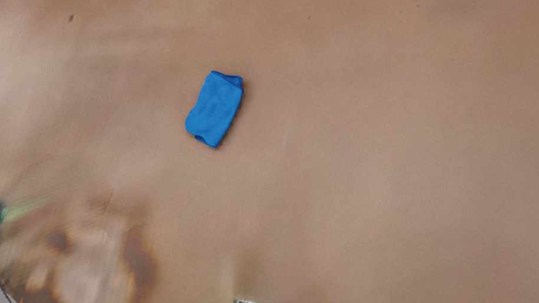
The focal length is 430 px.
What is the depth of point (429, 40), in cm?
78.6
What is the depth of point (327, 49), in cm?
89.5
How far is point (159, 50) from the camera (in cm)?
118.2
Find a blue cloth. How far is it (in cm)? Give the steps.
Pixel: (215, 91)
Edge pixels: (198, 141), (230, 75)
Size in pixels = sqrt((230 - 198)^2 + (141 - 75)^2) = 73 px
Physical size ≈ 16.7 cm
Depth = focal length * physical size / size in pixels = 430 * 16.7 / 73 = 98.4 cm
